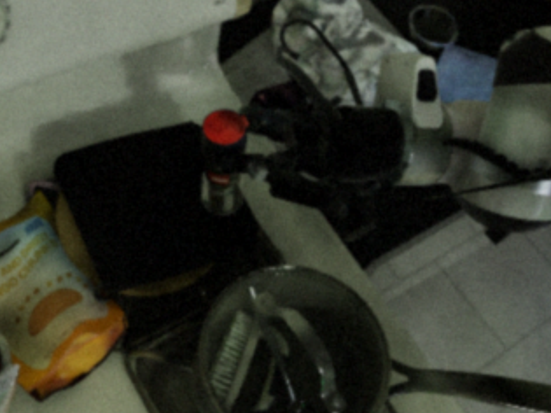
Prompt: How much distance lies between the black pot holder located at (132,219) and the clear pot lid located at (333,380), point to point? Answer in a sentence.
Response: My estimate is 27.5 centimeters.

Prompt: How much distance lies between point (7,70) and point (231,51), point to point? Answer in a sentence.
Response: My estimate is 55.7 centimeters.

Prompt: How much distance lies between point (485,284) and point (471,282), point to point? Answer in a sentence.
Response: My estimate is 4.2 centimeters.

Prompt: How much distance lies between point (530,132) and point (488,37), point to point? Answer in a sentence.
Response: My estimate is 75.4 centimeters.

